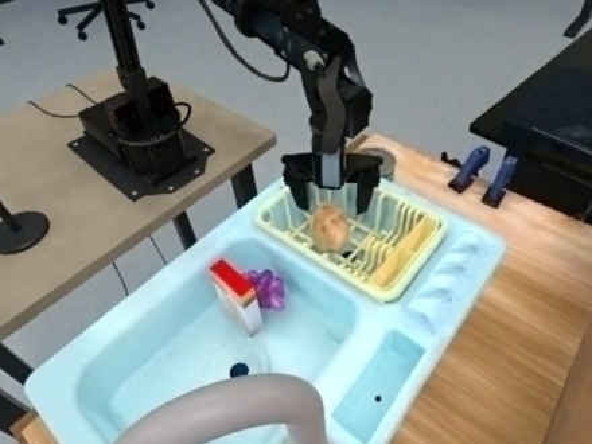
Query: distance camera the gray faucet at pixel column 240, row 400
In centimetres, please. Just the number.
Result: 15.9
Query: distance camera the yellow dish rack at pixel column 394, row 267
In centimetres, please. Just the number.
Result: 44.7
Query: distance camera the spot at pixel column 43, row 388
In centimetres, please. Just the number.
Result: 36.4
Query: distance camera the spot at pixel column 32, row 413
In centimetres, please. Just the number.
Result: 45.0
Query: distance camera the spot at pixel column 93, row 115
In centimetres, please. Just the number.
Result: 72.0
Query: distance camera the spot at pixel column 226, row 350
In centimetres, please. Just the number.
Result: 43.5
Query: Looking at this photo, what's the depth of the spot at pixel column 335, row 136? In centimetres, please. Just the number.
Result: 33.8
